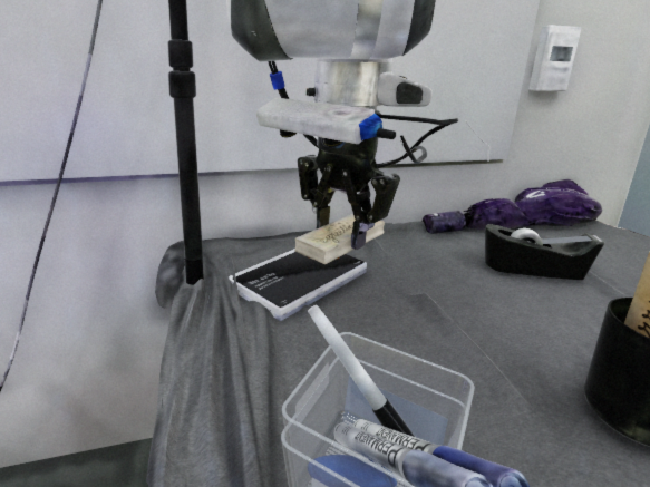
[INFO] the black tape dispenser at (507, 259) z distance from camera: 66.8 centimeters
[INFO] the black rectangular slab at (269, 278) z distance from camera: 56.9 centimeters
[INFO] the white marker at (330, 333) z distance from camera: 30.9 centimeters
[INFO] the point at (386, 16) z distance from camera: 30.9 centimeters
